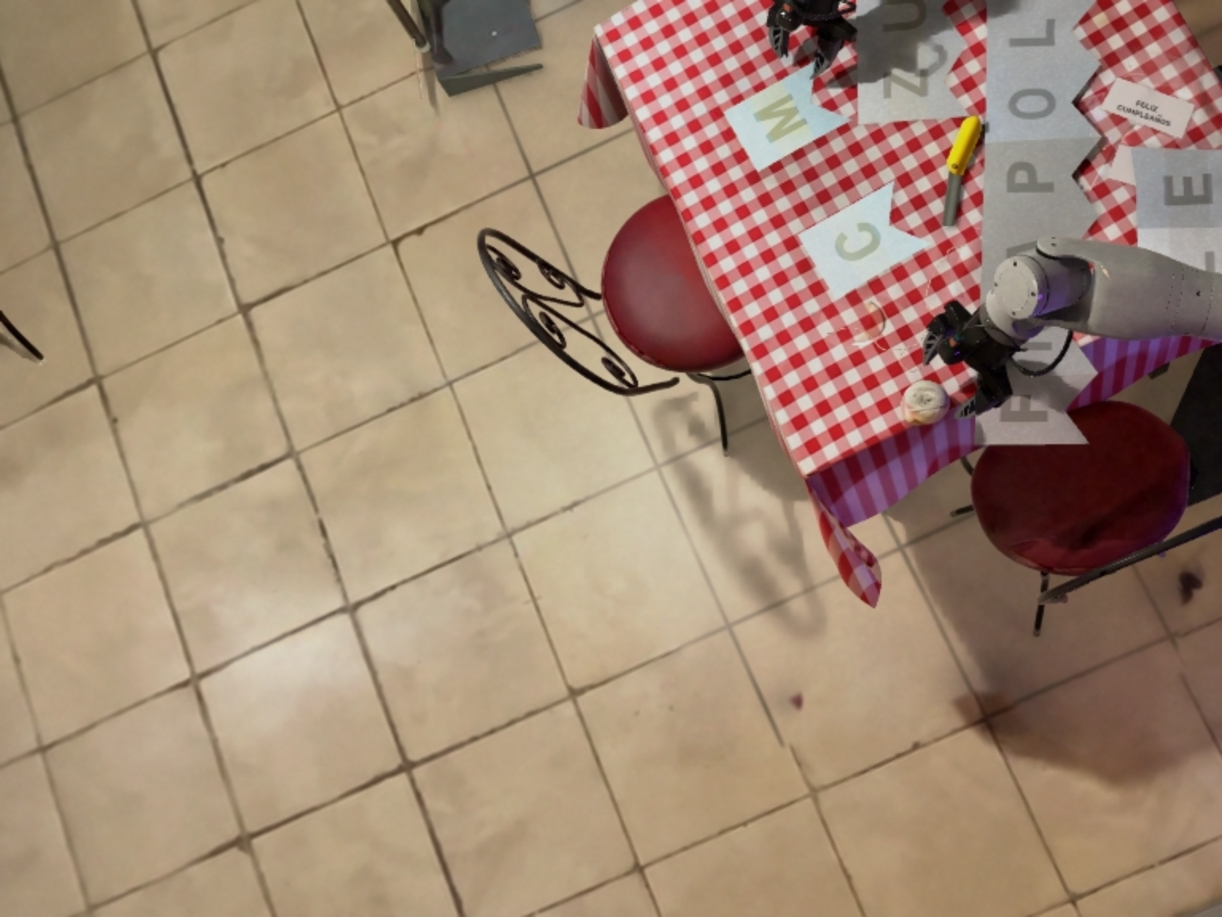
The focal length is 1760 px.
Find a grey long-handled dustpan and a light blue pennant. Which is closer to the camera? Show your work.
Grey long-handled dustpan: at (479, 35), depth ~ 364.1 cm
Light blue pennant: at (842, 250), depth ~ 252.6 cm
Comparison: 252.6 < 364.1
Answer: light blue pennant
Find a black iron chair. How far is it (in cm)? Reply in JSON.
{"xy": [669, 311], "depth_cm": 284.2}
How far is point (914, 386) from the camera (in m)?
2.42
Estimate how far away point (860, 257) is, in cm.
251.8
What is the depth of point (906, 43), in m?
2.58
